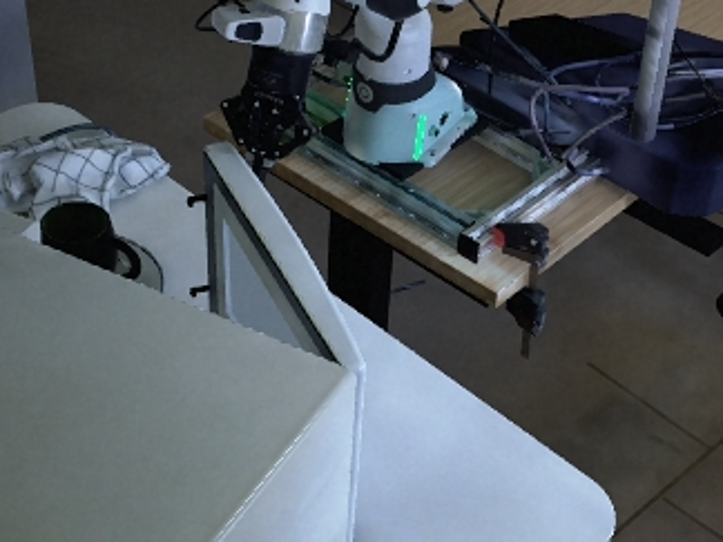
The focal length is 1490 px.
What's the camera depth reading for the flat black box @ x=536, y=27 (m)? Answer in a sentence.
From the viewpoint of this photo, the flat black box @ x=536, y=27 is 2.43 meters away.
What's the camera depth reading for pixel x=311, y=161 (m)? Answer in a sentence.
From the viewpoint of this photo, pixel x=311, y=161 is 2.33 meters away.
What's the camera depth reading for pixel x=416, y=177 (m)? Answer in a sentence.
From the viewpoint of this photo, pixel x=416, y=177 is 2.32 meters away.
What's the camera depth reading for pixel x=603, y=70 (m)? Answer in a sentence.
From the viewpoint of this photo, pixel x=603, y=70 is 2.39 meters away.
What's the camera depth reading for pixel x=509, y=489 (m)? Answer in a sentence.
From the viewpoint of this photo, pixel x=509, y=489 is 1.85 meters away.
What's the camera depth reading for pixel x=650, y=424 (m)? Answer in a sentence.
From the viewpoint of this photo, pixel x=650, y=424 is 2.97 meters away.
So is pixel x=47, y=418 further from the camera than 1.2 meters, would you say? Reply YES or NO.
YES
